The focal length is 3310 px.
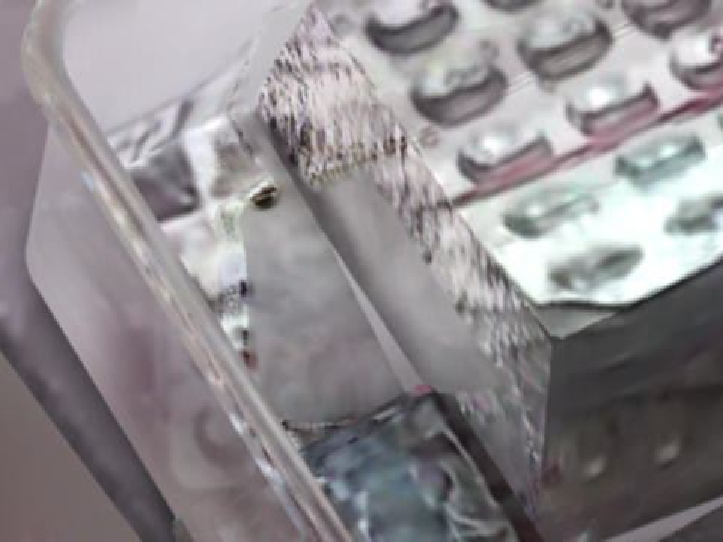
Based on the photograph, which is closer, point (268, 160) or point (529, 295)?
point (529, 295)

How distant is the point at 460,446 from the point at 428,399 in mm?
10

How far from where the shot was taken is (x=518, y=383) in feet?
1.91

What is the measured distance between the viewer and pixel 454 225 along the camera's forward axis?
57.5 cm

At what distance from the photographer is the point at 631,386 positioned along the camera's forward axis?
1.916 feet

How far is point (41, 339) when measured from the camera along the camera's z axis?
1.963ft

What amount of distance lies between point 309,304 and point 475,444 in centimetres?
4.1

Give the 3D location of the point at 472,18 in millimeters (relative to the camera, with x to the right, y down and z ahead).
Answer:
(20, -45, 588)

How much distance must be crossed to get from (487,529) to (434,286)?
0.04 meters

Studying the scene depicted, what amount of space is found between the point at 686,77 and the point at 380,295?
69 mm

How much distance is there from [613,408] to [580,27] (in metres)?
0.07

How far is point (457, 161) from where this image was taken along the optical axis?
575 mm

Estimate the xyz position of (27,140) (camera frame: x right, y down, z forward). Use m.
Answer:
(-0.062, -0.024, 0.612)

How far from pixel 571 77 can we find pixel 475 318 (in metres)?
0.05

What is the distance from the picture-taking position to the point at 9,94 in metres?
0.61

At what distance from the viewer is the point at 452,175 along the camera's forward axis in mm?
574

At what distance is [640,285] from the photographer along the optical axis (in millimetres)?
573

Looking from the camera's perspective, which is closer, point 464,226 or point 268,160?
point 464,226

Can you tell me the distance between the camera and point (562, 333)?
0.56 m

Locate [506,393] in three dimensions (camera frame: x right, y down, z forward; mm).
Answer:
(26, 22, 587)
